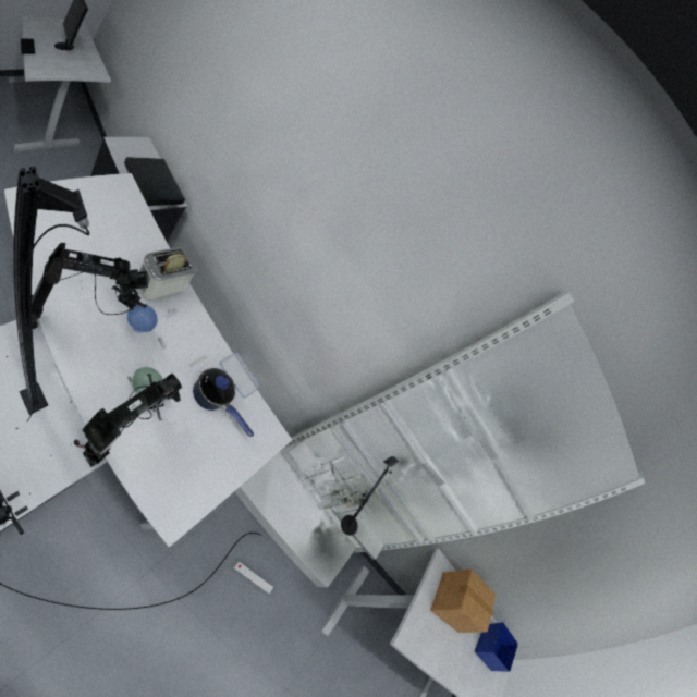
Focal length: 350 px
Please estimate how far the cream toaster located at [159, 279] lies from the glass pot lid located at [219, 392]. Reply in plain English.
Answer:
The Euclidean distance from the cream toaster located at [159, 279] to the glass pot lid located at [219, 392] measures 0.54 metres.
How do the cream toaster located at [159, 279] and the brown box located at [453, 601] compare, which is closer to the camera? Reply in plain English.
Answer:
The nearer to the camera, of the cream toaster located at [159, 279] and the brown box located at [453, 601], is the cream toaster.
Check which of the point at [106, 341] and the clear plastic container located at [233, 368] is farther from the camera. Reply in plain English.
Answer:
In terms of distance to the camera, between the point at [106, 341] and the clear plastic container located at [233, 368] the larger belongs to the clear plastic container located at [233, 368].
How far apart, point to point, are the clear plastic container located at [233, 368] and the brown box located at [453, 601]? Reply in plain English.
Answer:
The vector from the clear plastic container located at [233, 368] to the brown box located at [453, 601] has a length of 1.83 metres.
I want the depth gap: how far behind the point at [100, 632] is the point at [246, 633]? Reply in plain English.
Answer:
The depth of the point at [246, 633] exceeds that of the point at [100, 632] by 0.53 metres.
